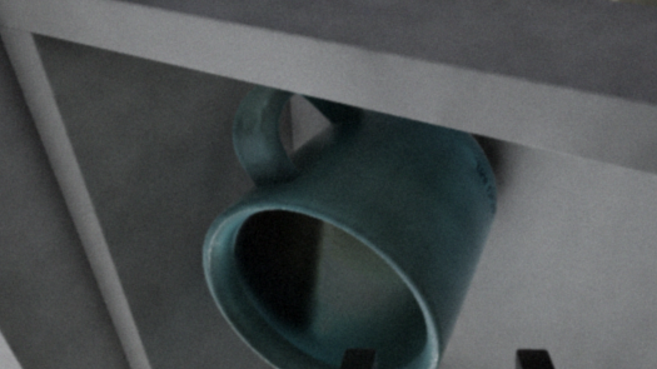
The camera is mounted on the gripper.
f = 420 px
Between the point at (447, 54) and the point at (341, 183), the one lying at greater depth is the point at (341, 183).
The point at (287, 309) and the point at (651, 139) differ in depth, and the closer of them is the point at (651, 139).
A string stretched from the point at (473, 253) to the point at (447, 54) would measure 88 millimetres.
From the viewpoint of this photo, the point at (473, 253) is 138 millimetres away.
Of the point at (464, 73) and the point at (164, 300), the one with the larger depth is the point at (164, 300).
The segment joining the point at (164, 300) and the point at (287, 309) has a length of 45 millimetres.
